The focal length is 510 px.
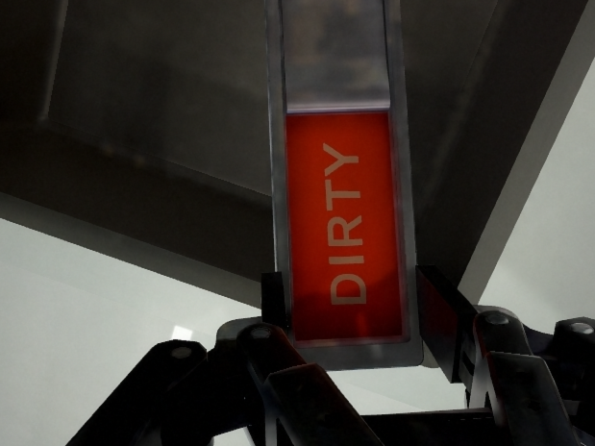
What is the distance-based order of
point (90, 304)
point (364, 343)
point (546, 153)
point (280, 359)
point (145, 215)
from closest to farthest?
point (280, 359), point (364, 343), point (546, 153), point (90, 304), point (145, 215)

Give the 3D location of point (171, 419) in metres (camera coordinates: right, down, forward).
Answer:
(-0.029, 0.046, 0.118)

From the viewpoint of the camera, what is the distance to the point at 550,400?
0.091m

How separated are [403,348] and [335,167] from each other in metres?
0.065

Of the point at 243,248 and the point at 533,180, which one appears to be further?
the point at 243,248

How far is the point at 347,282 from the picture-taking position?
0.173m

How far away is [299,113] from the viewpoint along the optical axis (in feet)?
0.572

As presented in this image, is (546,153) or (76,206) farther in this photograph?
(76,206)

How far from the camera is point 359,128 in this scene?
0.178 m

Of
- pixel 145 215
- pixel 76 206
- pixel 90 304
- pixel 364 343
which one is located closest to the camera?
pixel 364 343

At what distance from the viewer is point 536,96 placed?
12.55 inches

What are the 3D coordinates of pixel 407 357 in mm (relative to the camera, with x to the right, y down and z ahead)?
(36, 44, 166)

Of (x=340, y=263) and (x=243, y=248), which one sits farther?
(x=243, y=248)

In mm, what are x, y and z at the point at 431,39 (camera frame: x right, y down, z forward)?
(126, -172, 476)

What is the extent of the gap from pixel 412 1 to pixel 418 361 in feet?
1.312

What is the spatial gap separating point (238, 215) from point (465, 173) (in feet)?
0.672

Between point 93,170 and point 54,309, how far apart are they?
6.93 inches

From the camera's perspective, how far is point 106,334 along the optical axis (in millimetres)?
323

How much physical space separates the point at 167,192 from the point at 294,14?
1.050ft

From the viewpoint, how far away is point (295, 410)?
8.9 centimetres

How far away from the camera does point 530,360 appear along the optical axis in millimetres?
103

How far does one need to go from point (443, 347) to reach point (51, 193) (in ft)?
1.081

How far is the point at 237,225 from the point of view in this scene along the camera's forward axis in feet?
1.468
